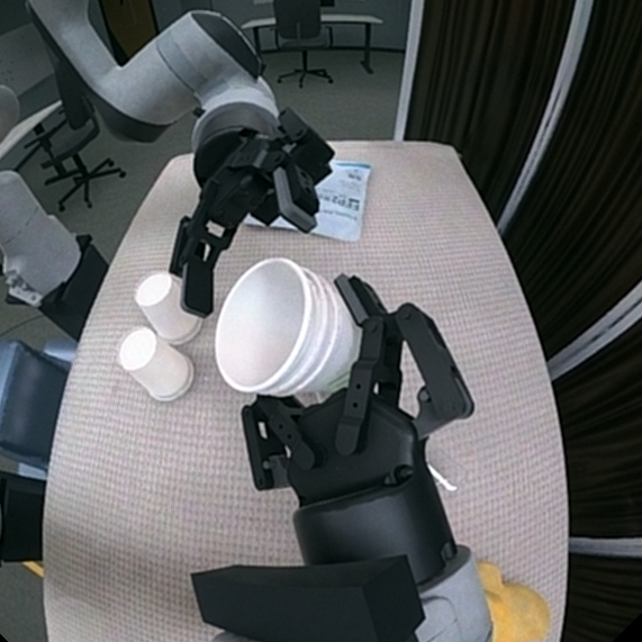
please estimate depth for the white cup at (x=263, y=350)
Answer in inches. 7.8 inches
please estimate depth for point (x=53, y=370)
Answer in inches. 17.9 inches
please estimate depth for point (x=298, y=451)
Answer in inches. 6.0 inches
